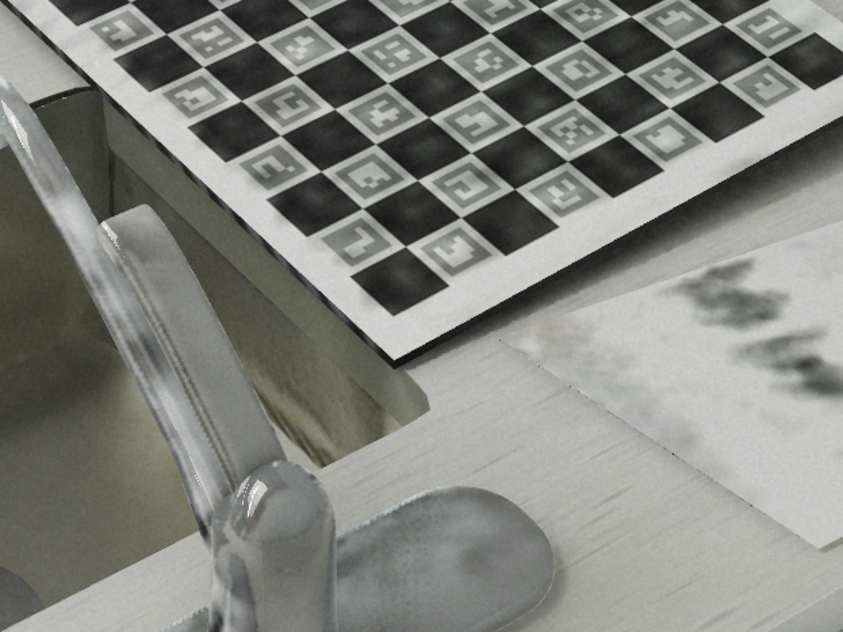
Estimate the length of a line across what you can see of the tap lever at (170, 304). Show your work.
Physical size ≈ 10.0 cm
Edge pixels: (121, 212), (258, 468)
Size in pixels = √((258 − 121)² + (468 − 212)²) = 290 px
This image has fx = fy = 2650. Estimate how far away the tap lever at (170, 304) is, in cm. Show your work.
Depth = focal length × physical size ÷ size in pixels = 2650 × 10.0 ÷ 290 = 91.4 cm
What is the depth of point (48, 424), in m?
1.25
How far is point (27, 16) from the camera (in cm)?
123.7
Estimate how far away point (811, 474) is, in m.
1.04
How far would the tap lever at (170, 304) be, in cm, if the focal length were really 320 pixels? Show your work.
Depth = focal length × physical size ÷ size in pixels = 320 × 10.0 ÷ 290 = 11.0 cm
